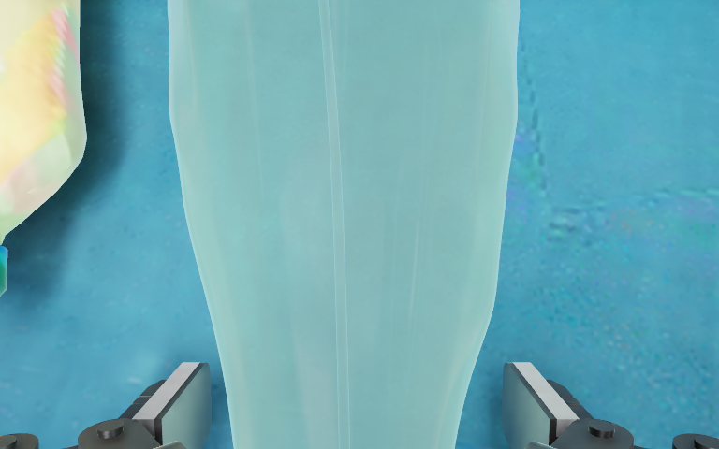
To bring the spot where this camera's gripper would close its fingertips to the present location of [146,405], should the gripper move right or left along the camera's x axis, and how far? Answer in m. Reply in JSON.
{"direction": "left", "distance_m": 0.049}

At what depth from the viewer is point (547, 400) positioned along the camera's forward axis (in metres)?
0.125

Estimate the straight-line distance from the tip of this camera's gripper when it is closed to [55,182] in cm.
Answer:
11.3

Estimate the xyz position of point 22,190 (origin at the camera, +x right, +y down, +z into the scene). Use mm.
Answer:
(-100, -10, 156)

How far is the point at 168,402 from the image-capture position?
12.4 centimetres

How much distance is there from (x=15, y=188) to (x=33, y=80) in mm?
32

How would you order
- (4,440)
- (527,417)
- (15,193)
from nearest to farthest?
(4,440) → (527,417) → (15,193)

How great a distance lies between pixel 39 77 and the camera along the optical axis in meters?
0.154

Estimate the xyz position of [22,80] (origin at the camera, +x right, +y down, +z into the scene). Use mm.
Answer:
(-95, -41, 149)

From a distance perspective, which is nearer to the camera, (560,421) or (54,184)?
(560,421)

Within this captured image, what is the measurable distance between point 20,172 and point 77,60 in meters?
0.047

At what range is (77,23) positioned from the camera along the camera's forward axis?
7.13 inches

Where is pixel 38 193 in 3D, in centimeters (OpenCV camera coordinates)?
(-9.9, -1.0, 16.3)

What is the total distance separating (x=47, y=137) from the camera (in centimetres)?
15.5

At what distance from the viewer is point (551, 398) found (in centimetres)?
12.6

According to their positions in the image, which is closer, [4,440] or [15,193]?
[4,440]

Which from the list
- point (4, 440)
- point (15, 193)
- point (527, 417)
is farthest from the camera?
point (15, 193)

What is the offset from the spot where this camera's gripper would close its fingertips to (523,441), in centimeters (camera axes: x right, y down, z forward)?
(4.2, 0.6, -2.6)

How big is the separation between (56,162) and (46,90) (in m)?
0.021

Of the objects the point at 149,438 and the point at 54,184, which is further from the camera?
the point at 54,184

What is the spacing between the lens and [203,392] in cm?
14.7

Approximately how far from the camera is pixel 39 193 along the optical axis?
16.3 centimetres

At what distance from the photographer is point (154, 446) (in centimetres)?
10.2

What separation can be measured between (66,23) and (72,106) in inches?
1.15

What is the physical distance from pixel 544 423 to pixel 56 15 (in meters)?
0.182
